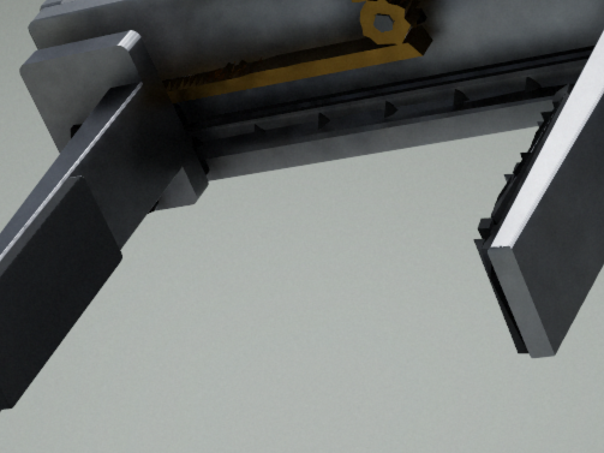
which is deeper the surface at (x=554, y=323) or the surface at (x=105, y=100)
The surface at (x=105, y=100).
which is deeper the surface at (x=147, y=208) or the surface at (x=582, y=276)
The surface at (x=147, y=208).
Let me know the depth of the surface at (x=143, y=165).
Roughly 44.1 centimeters.
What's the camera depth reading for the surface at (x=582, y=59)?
Roughly 41.6 centimeters.
